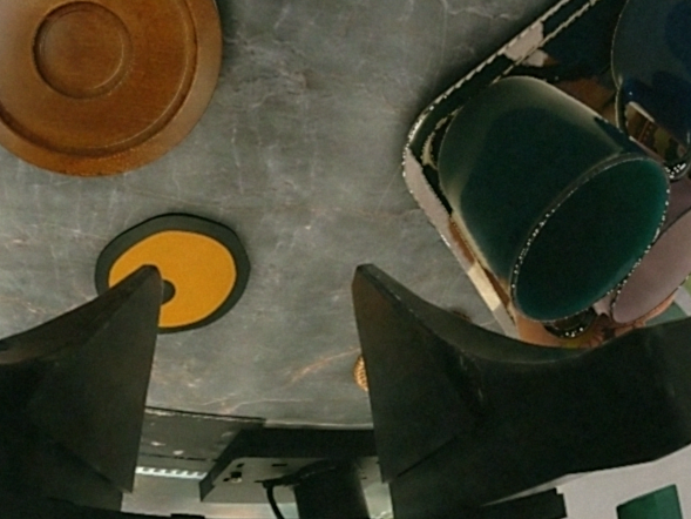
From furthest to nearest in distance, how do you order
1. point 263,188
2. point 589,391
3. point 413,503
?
1. point 263,188
2. point 413,503
3. point 589,391

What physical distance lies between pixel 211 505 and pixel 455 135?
49.8 cm

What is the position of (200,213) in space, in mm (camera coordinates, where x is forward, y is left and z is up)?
(222, 71, 22)

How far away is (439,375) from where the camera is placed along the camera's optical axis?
8.5 centimetres

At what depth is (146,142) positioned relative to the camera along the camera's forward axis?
0.575 feet

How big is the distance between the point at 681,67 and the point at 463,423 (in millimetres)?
210

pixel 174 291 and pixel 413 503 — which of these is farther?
pixel 174 291

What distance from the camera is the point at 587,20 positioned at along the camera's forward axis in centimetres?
20.9

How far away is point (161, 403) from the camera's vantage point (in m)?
0.328

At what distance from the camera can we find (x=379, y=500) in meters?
0.638

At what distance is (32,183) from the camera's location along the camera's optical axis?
183 mm

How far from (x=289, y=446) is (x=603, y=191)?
0.314 m

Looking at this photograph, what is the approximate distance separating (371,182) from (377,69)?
61 millimetres

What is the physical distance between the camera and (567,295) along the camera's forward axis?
0.219 metres

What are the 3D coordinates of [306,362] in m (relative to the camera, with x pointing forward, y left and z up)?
(0.334, 0.026, -0.073)

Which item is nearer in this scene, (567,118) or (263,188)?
(567,118)

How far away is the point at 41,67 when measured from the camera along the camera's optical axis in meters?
0.144
